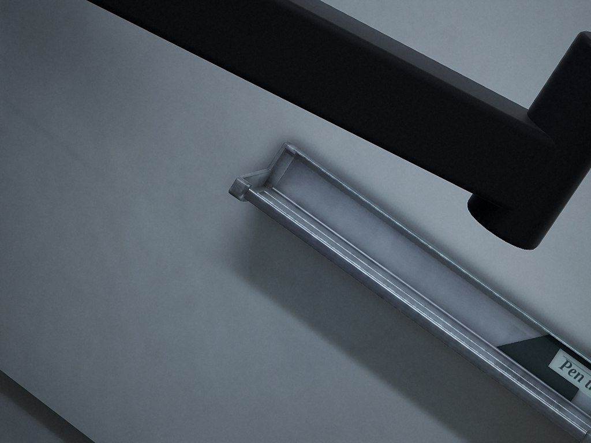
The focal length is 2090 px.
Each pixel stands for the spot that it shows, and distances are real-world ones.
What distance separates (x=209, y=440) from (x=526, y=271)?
272mm

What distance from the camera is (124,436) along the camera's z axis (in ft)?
5.106

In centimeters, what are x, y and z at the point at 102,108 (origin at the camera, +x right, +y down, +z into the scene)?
(-14.1, -8.3, 152.9)

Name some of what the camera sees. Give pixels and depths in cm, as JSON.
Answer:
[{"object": "silver whiteboard tray", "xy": [557, 389], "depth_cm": 143.6}]

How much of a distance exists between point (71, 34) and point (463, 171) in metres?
0.935

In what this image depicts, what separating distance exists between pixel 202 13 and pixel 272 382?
93.6 cm

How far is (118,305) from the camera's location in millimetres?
1545

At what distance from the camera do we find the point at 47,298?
5.129ft

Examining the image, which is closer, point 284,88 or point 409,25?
point 284,88

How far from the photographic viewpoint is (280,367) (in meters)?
1.508

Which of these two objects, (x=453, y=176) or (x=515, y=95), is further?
(x=515, y=95)

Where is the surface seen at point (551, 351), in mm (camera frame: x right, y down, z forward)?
(175, 89, 1435)

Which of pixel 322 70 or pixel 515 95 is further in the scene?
pixel 515 95

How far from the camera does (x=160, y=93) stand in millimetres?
1512

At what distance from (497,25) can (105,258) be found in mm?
342

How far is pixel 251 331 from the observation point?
1512mm

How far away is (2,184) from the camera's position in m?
1.564

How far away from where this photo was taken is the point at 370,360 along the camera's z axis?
1.484m
